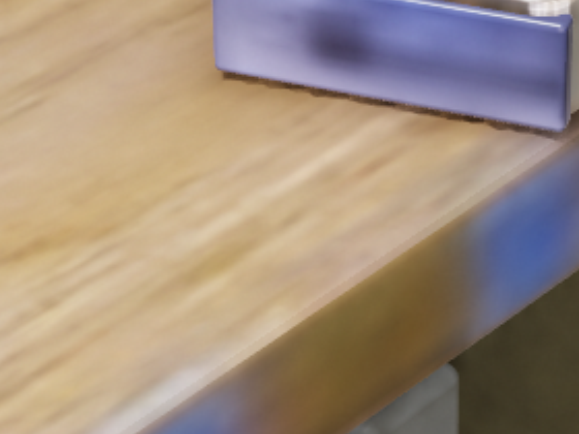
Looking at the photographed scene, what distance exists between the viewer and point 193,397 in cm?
44.1

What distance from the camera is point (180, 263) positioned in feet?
1.512

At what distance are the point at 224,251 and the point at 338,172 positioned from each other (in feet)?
0.075

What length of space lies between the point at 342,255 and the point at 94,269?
32mm

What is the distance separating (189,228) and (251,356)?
0.027 meters

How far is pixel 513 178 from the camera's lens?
0.477 m

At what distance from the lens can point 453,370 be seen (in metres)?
1.233

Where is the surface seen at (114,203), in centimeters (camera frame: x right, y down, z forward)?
(-2.3, -0.2, 47.2)

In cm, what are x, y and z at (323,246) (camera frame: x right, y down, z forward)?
(0.4, 0.4, 46.3)

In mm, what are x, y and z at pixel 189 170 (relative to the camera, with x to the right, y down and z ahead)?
(-13, -6, 478)

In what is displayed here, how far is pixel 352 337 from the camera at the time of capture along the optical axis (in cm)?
46.2

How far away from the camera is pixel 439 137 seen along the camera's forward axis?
1.586 feet

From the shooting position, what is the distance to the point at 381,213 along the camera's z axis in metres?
0.469

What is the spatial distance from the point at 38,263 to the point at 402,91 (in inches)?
2.27

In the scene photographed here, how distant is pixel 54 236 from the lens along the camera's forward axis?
466 millimetres

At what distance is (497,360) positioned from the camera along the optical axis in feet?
4.028
